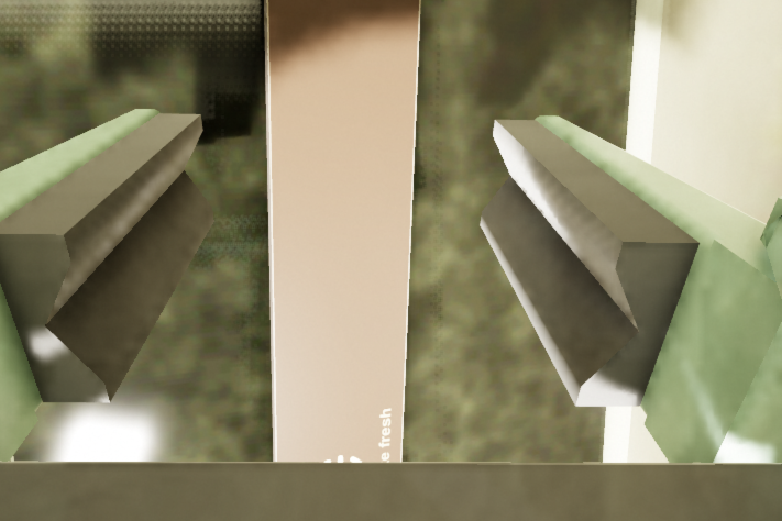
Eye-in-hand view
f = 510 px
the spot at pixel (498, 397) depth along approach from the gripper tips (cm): 1.8
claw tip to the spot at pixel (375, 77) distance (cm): 2.0
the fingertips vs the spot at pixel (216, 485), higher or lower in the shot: higher
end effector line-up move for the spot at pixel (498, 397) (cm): right: 4.4, down: 7.9
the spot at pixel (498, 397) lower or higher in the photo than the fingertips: lower
